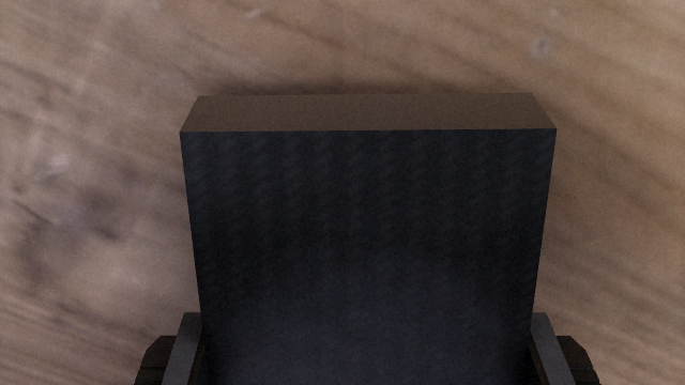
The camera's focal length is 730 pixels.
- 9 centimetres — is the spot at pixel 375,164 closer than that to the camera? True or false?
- false
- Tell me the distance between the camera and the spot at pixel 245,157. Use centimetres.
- 13.1 centimetres
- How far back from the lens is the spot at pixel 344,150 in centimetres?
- 13.0 centimetres
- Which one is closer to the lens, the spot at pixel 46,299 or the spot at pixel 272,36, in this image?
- the spot at pixel 272,36
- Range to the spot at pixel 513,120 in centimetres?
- 13.2 centimetres
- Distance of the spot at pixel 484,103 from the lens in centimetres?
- 14.0 centimetres
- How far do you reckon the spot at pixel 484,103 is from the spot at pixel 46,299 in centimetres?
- 14.3 centimetres
